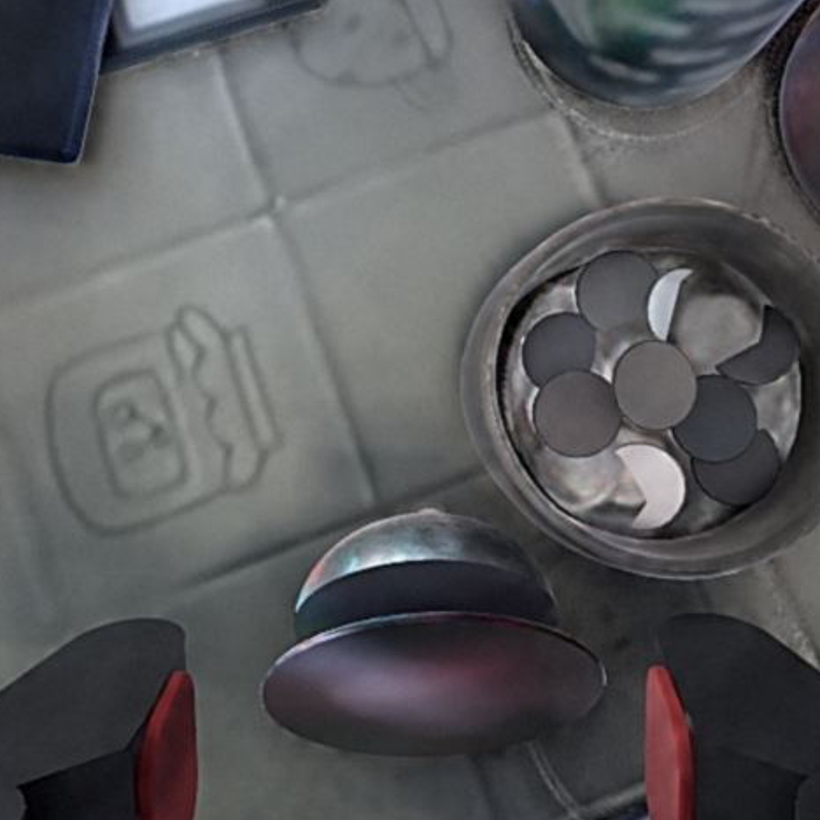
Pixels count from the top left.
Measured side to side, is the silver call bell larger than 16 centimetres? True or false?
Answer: false
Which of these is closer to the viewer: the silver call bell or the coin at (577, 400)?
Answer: the silver call bell
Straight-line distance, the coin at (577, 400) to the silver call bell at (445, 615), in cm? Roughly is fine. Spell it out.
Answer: seven centimetres
